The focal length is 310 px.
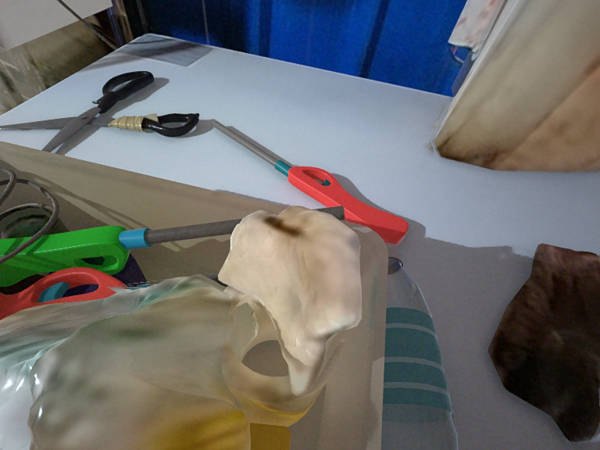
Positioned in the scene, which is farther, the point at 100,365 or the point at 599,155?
the point at 599,155

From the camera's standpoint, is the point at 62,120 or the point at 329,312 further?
the point at 62,120

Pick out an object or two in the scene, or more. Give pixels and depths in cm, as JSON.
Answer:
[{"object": "black handled scissors", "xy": [151, 122], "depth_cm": 38.5}, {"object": "cream rag", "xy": [304, 307], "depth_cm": 12.5}, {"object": "red long lighter", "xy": [392, 231], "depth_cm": 30.4}]

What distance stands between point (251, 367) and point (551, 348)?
9.28 inches

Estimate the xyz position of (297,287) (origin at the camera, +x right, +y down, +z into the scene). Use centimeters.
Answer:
(-0.1, 2.7, 13.3)

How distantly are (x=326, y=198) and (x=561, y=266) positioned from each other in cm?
23.8

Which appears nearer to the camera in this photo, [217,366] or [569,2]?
[217,366]

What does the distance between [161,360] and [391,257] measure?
188 mm

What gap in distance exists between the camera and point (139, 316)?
112 millimetres

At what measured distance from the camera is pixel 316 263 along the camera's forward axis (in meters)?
0.120

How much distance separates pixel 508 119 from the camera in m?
0.355

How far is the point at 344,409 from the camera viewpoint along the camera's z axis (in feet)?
0.537

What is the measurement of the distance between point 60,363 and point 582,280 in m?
0.384

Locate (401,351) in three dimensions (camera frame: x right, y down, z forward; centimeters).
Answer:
(6.2, 7.7, 18.7)

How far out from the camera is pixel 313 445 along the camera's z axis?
19.4 cm

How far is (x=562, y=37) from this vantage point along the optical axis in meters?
0.282

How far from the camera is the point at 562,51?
0.950 ft

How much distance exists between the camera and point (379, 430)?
0.432 feet
